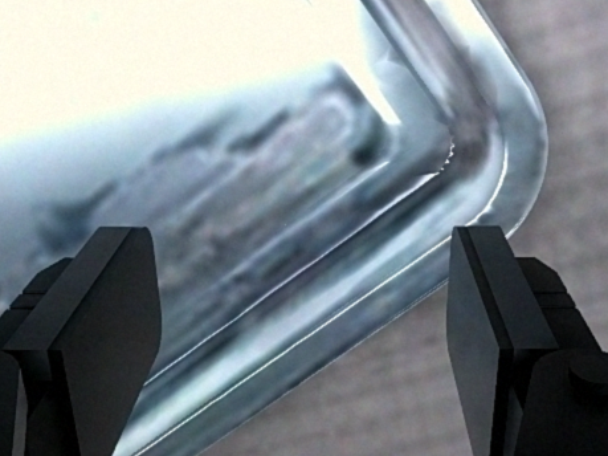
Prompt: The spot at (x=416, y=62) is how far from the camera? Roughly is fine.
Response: Around 8 in.

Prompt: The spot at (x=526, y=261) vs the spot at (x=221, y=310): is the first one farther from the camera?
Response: No.

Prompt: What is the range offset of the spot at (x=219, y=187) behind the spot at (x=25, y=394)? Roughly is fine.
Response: Around 5 in.

